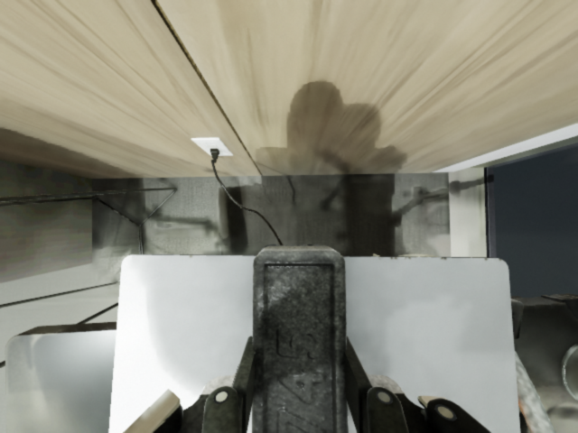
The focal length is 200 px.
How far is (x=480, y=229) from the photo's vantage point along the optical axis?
42.71 inches

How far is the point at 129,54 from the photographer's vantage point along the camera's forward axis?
289 mm

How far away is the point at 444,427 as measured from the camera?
0.06m

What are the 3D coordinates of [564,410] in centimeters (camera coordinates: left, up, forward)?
(-27.5, -19.4, 19.6)

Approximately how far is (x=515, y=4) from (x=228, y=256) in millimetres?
425

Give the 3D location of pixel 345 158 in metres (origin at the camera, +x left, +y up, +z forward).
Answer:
(-0.231, 0.238, 0.803)

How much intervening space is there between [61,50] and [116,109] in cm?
15.7

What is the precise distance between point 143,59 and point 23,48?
153 millimetres

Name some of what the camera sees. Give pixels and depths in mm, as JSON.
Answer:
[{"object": "dark grey oblong block", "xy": [285, 298], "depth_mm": 105}]

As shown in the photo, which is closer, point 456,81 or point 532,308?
point 532,308

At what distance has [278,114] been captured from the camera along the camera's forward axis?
1.504 ft

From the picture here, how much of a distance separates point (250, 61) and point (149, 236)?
3.669ft

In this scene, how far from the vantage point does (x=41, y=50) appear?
10.98 inches

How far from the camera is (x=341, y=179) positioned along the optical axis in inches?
43.04

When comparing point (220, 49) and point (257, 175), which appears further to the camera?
point (257, 175)

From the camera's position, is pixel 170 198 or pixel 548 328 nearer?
pixel 548 328

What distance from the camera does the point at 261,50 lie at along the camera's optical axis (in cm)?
28.6

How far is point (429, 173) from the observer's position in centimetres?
109.3
